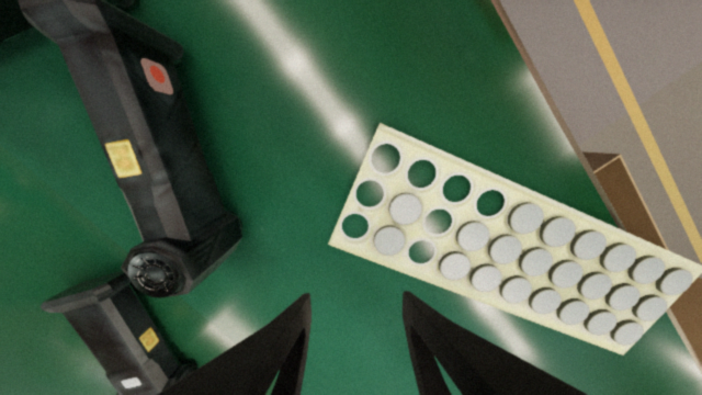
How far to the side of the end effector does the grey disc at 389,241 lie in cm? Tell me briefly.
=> 3.1 cm to the right, roughly.
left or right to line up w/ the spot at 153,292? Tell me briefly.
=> My answer: left.
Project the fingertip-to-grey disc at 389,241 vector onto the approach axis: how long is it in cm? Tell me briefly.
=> 8.1 cm ahead.
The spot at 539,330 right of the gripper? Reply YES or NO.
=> YES
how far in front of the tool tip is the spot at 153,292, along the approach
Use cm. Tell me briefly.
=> 1.7 cm along the approach axis.
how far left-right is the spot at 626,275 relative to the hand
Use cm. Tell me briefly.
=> 24.7 cm to the right.
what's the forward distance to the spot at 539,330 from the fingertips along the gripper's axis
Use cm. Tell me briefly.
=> About 8.5 cm.
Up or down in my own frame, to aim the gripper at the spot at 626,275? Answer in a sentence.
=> Shift down.
